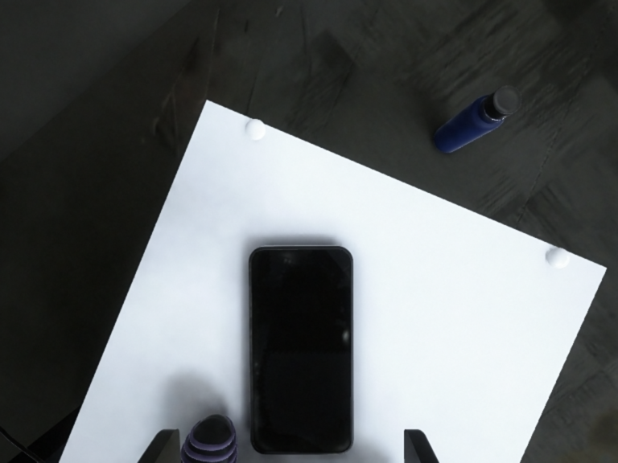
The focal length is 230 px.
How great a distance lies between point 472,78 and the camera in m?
0.755

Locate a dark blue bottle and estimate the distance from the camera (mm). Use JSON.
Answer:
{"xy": [500, 100], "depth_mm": 522}

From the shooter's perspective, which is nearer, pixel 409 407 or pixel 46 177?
pixel 409 407

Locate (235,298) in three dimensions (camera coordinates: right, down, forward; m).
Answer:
(-0.050, 0.046, 0.155)

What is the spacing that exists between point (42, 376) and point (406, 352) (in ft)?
4.064

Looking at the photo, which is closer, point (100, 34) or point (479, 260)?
point (479, 260)

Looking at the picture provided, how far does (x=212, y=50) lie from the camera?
29.91 inches

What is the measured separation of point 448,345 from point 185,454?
0.173 m

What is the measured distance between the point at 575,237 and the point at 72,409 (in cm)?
181.4

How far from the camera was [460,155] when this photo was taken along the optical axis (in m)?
0.759

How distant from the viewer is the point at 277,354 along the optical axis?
5.73 inches

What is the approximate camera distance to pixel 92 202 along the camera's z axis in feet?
2.523

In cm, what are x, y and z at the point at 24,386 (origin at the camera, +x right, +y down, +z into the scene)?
(-98.1, 53.4, 77.9)

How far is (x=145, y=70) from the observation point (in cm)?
76.2

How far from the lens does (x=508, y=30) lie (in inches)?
29.62

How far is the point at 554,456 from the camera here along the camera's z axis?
769mm

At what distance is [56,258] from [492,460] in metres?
1.168
